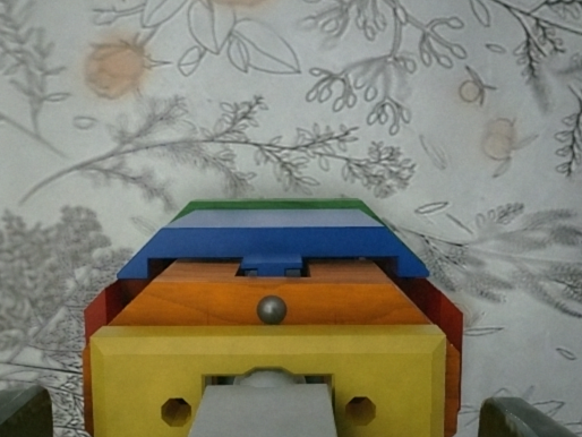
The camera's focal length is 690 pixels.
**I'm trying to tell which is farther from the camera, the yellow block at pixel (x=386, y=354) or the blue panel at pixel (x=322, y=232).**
the blue panel

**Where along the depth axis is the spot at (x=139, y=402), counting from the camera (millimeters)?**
125 mm

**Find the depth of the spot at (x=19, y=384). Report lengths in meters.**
0.238 m

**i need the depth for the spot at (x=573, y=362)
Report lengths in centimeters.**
23.8 cm

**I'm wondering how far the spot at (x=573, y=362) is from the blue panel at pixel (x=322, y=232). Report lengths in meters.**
0.130 m

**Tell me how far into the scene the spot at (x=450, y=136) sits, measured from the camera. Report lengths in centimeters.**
23.2 cm

